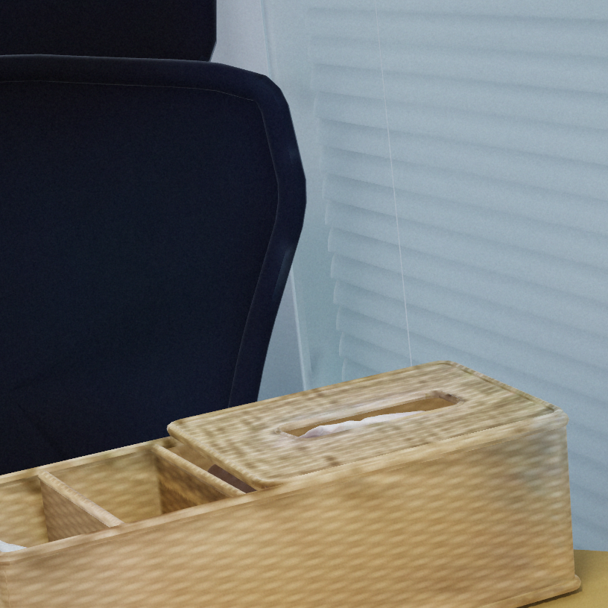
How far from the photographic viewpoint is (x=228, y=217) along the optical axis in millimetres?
1612

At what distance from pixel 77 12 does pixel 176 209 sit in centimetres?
21.8

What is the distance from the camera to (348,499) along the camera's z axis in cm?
93.1

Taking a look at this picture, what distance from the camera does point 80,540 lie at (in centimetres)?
87.0

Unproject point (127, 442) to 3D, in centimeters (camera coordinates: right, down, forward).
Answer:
(-14.8, 11.6, 164.0)

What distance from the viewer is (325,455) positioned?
952 millimetres

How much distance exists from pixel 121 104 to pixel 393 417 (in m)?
0.71

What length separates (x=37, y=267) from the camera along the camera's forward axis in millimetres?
1677

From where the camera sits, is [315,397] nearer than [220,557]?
No

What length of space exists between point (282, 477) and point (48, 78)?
32.37 inches

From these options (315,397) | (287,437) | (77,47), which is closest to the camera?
(287,437)

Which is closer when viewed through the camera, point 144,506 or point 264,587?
point 264,587

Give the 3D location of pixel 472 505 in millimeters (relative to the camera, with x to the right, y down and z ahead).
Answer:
(83, 99, 964)

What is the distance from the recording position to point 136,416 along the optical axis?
164.3cm

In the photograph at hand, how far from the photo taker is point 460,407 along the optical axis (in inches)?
39.71

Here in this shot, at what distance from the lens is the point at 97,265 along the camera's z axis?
5.424ft

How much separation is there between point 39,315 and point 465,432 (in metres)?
0.77

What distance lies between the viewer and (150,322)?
1.64 meters

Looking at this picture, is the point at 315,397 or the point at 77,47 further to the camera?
the point at 77,47

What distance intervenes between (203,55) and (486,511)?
77.7 centimetres

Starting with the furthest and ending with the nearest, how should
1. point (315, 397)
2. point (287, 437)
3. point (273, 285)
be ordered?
point (273, 285) > point (315, 397) > point (287, 437)

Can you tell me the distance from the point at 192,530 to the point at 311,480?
0.06 metres

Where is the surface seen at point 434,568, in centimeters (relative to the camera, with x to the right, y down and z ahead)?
(6.4, 12.9, 96.0)
